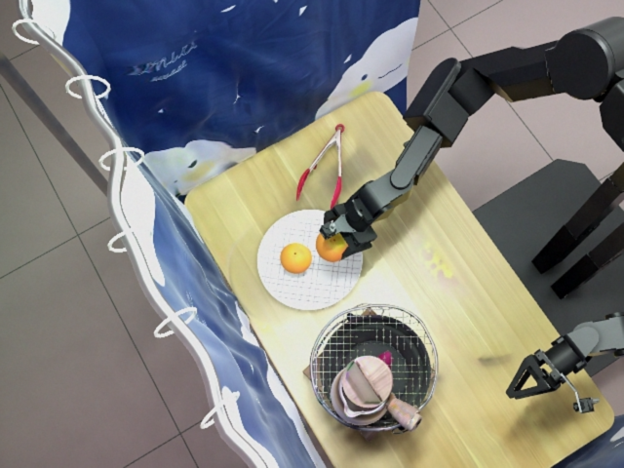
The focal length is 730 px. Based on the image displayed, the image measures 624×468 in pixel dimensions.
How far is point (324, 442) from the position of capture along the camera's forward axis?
1.63 metres

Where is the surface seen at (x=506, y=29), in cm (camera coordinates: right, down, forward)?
(74.8, -78.5, 278.8)

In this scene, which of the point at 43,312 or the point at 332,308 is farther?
the point at 43,312

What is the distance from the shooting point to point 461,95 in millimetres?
1534

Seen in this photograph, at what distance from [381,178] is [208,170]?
19.62 inches

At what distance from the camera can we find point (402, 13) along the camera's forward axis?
1.66 metres

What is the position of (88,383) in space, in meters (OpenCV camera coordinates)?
(-0.750, 0.502, 2.431)

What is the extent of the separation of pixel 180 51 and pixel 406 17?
2.138ft

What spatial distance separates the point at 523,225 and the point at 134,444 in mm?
1434

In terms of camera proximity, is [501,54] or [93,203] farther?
[93,203]

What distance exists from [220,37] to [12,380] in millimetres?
1677

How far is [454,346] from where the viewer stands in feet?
5.52

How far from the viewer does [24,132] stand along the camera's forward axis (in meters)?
2.74

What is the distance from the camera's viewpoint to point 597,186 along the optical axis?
90.70 inches

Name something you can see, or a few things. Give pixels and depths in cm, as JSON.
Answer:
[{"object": "orange", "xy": [295, 264], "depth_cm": 170.0}, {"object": "wooden teapot lid", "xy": [371, 376], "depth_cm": 138.5}]

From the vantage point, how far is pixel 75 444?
2.37 m

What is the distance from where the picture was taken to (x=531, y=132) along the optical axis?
2650 millimetres
